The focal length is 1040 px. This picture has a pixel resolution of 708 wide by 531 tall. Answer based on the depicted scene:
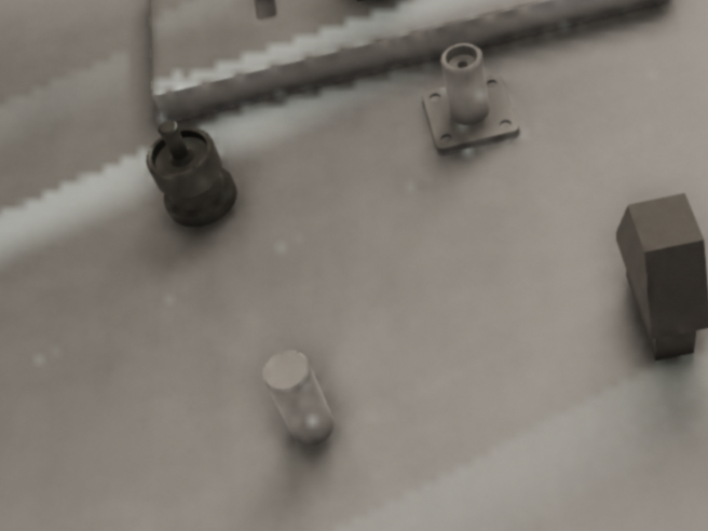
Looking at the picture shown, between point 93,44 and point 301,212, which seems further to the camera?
point 93,44

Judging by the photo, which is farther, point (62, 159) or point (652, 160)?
point (62, 159)

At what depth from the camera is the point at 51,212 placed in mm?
224

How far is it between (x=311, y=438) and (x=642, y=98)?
0.322 feet

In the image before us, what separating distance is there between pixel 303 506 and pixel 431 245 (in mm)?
56

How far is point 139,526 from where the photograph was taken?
17.6cm

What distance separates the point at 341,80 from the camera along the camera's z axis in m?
0.230

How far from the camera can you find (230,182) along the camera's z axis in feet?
0.701

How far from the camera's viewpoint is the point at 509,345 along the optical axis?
18.2cm

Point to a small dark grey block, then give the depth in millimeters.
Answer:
(667,262), 158 millimeters

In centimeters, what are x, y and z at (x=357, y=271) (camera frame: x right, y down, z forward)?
(0.1, 0.1, 19.8)

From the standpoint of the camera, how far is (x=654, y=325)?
0.538 ft

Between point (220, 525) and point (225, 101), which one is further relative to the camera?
point (225, 101)

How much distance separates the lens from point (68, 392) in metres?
0.195

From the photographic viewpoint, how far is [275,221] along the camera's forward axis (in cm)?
21.0

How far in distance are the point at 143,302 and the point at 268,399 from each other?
3.6cm

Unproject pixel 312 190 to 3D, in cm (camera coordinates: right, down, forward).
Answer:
(-0.8, -1.5, 21.3)
